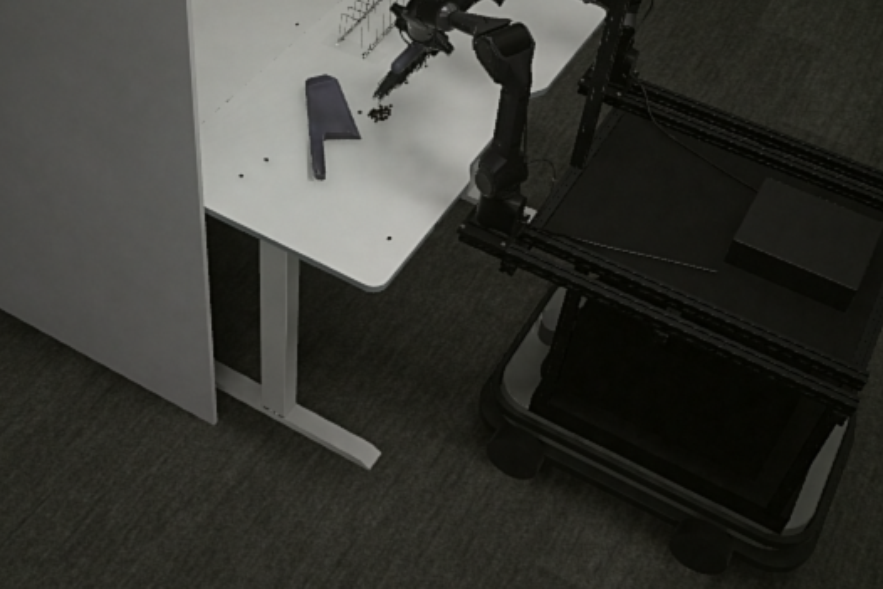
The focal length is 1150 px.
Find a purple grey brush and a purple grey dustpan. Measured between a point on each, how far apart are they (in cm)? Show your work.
Purple grey brush: at (400, 69), depth ~ 249.9 cm
Purple grey dustpan: at (324, 113), depth ~ 267.8 cm
Offset in the image plane ~ 18.2 cm
Depth offset = 267.8 - 249.9 = 17.9 cm
Distance = sqrt(offset in the image plane**2 + depth offset**2) = sqrt(18.2**2 + 17.9**2) = 25.5 cm
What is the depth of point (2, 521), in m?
2.76
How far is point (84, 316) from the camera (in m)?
2.97
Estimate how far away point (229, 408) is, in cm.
302.0
